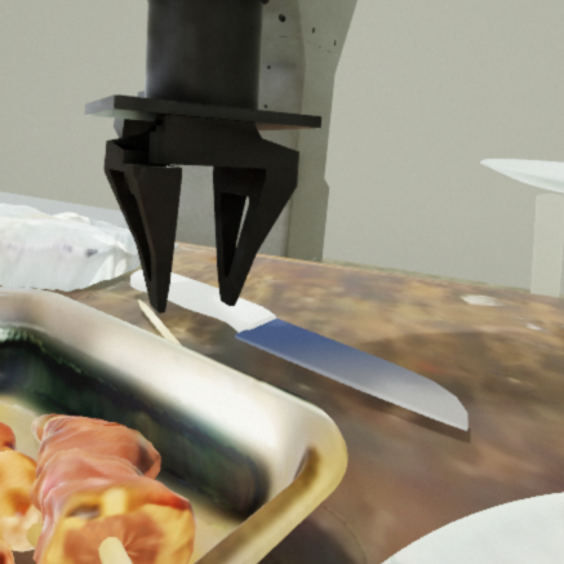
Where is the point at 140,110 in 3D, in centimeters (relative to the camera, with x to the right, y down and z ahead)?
(-6.0, -7.3, 24.3)

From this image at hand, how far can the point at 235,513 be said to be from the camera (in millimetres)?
212

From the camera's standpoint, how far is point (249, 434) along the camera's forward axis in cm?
22.0

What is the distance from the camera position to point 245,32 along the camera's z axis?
0.264 m

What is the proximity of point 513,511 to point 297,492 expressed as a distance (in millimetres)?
74

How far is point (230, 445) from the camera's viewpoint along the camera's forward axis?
22.4 cm

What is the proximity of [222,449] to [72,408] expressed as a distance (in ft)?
0.264

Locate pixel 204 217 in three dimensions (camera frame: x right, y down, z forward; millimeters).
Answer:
(-97, -82, 732)

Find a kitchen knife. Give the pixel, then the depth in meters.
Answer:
(340,355), 0.340 meters

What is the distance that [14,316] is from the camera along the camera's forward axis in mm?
293

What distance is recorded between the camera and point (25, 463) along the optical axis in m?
0.173

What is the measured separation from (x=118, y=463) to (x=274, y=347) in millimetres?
187

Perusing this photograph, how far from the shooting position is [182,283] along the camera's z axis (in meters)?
0.413

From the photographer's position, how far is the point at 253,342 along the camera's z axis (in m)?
0.349
